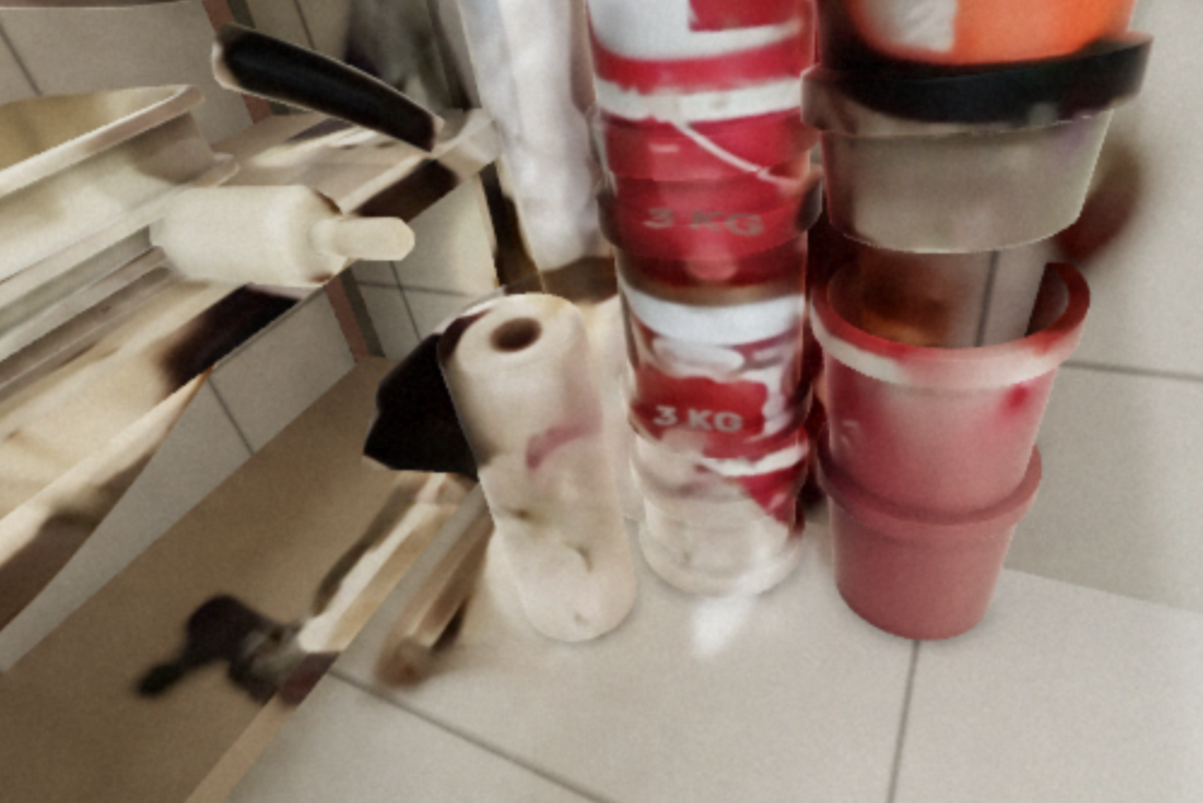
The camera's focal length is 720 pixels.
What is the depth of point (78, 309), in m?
0.42
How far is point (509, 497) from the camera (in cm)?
65.5
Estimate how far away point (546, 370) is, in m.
0.58
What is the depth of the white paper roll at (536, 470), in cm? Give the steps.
Real span ≈ 12.5 cm
Endpoints: (482, 489), (609, 446)
Apparent span = √((609 - 482)² + (489 - 446)²) = 134 px
Distance = focal length × real span / apparent span = 720 × 12.5 / 134 = 67.2 cm
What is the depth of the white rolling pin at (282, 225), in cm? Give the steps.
Real span ≈ 5.8 cm
Endpoints: (282, 185), (282, 284)
Apparent span = 284 - 185 = 99 px
Distance = focal length × real span / apparent span = 720 × 5.8 / 99 = 42.2 cm
